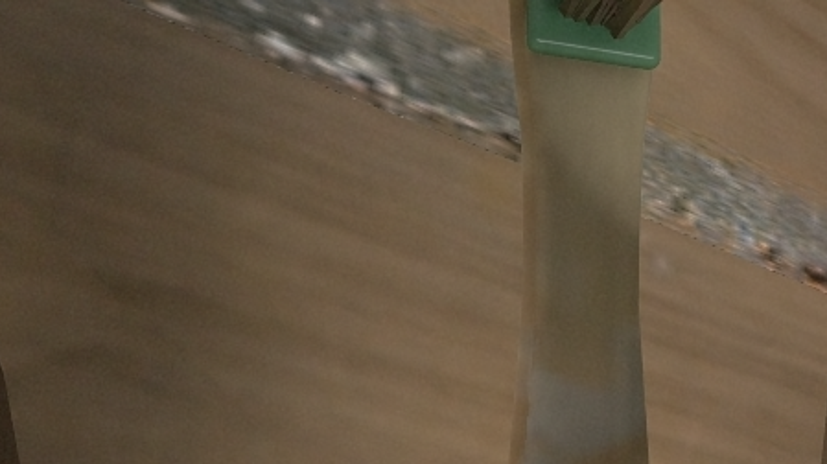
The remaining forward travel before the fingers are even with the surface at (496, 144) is 170 millimeters.
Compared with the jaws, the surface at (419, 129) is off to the left.
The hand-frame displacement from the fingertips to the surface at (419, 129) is 11 millimeters left, 28 millimeters down and 162 millimeters forward.
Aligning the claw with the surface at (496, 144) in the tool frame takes 2 millimeters right and 33 millimeters down.
